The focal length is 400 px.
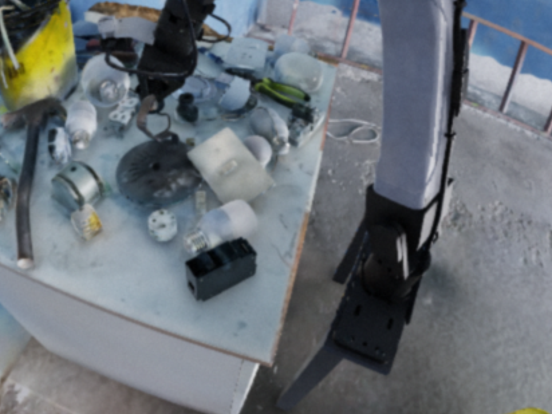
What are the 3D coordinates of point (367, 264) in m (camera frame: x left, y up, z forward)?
(-0.104, -0.065, 0.436)

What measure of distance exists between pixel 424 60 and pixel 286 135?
311 millimetres

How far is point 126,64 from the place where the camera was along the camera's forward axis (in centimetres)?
65.8

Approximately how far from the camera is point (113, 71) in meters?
0.54

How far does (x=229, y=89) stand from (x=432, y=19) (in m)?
0.40

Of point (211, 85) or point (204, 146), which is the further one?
point (211, 85)

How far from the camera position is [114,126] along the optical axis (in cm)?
56.1

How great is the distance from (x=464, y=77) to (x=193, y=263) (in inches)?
11.56

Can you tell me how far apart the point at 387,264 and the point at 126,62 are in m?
0.60

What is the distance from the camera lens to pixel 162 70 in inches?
18.20

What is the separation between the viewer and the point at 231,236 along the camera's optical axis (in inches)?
17.19

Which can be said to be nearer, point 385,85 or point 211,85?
point 385,85

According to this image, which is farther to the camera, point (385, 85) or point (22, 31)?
point (22, 31)

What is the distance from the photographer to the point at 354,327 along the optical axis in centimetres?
40.9

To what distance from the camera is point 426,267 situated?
400mm

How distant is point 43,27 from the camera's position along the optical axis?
1.581 feet

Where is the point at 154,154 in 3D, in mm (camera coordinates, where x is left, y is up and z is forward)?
(170, 74, 535)
